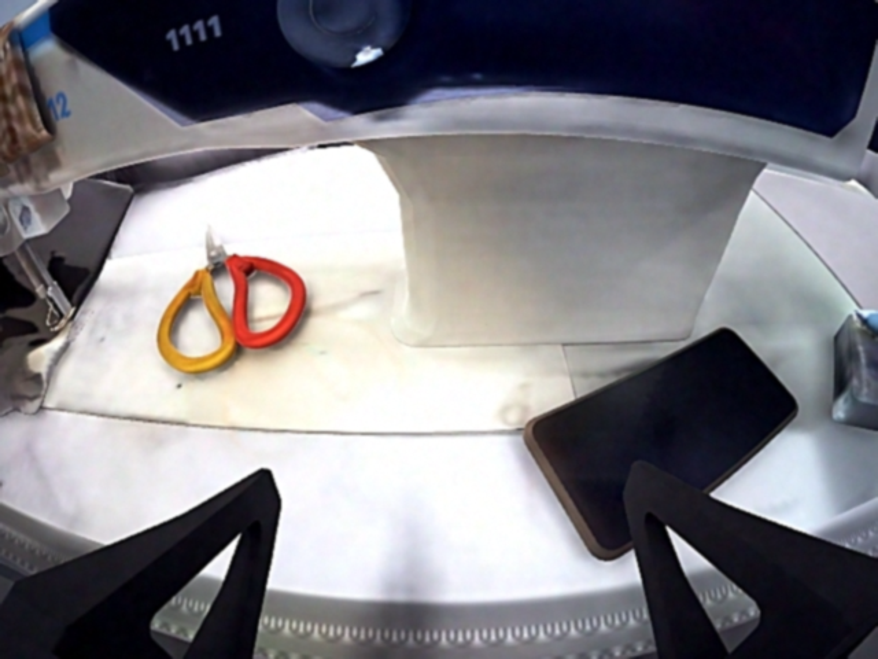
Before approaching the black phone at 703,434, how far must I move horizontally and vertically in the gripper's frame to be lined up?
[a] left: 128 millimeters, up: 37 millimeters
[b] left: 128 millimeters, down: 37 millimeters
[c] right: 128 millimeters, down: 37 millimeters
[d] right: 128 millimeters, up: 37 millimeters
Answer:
c
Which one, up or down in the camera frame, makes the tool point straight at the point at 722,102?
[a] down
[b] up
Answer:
b
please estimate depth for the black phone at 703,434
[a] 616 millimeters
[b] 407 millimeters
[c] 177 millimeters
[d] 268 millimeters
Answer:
c
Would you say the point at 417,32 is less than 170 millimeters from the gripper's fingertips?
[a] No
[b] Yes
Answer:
b
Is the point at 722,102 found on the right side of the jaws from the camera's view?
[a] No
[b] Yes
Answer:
b
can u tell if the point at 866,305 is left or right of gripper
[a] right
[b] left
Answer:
a
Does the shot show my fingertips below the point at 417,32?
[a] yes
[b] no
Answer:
a
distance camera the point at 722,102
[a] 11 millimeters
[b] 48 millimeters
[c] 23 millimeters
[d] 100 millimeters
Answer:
d
